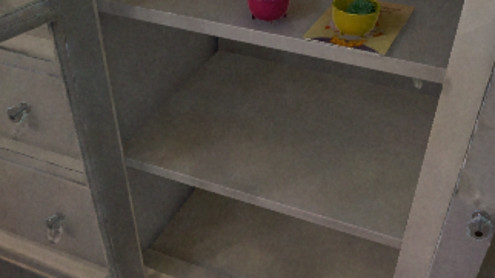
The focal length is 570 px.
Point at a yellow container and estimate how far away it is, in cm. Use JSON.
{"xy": [352, 26], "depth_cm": 68.6}
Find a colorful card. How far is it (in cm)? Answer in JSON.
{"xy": [386, 28], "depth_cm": 72.0}
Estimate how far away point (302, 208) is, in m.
0.89
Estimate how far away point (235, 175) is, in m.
0.95
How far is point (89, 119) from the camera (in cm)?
84.2
